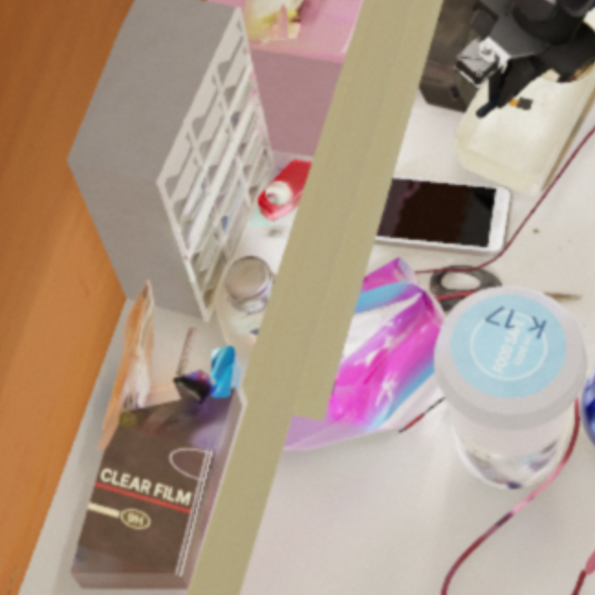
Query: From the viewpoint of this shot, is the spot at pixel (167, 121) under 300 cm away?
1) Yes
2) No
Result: 1) Yes
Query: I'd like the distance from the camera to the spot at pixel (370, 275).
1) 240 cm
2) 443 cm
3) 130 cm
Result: 3) 130 cm
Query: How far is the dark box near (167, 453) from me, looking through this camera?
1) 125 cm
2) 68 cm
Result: 1) 125 cm
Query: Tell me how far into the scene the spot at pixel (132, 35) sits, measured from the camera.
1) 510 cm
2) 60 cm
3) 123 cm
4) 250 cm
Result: 3) 123 cm
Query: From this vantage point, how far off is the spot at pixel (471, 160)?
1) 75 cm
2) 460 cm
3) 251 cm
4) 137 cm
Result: 4) 137 cm
